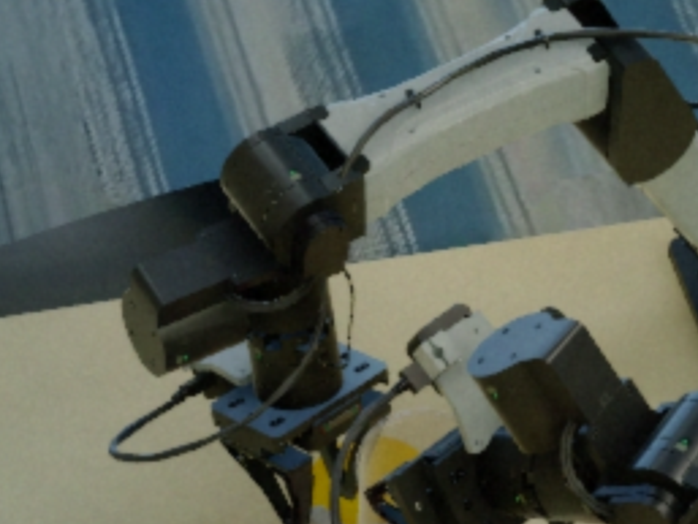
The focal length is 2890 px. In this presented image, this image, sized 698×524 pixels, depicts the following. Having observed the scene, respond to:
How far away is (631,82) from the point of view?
1777 mm

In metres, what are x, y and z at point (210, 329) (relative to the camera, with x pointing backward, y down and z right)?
(-1.750, 0.041, -0.084)

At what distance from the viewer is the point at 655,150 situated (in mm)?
1845

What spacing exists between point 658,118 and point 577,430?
29.3 centimetres

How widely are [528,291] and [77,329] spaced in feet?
1.124

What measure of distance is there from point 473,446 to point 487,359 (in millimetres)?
92

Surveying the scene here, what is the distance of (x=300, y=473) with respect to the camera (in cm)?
181.5

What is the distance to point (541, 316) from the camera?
1.625m

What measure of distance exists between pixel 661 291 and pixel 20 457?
0.505 m

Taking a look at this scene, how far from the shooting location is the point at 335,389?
1823 mm

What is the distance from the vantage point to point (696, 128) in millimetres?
1853

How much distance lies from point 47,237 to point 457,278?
0.559 metres

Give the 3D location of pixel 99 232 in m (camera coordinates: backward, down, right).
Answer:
(-2.636, -0.027, -0.227)

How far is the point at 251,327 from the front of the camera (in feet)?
5.894

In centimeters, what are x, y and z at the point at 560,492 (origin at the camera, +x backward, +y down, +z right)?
(-163.7, 13.1, 12.0)

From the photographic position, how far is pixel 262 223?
5.644ft

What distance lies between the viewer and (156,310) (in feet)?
5.662
